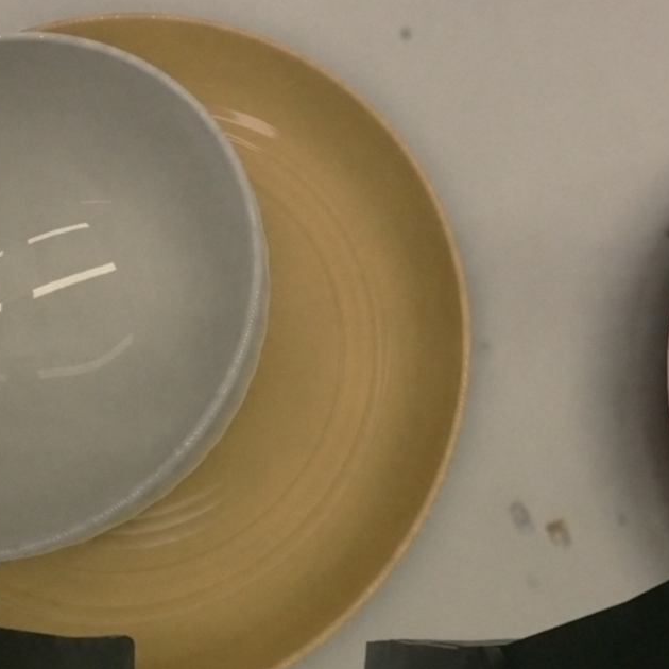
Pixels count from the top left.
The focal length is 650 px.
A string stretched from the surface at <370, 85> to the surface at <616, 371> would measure 12.2 centimeters.
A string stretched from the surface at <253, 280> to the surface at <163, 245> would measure 6.7 centimeters.
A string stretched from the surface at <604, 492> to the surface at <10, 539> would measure 15.6 centimeters.
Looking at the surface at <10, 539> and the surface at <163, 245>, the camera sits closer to the surface at <10, 539>.
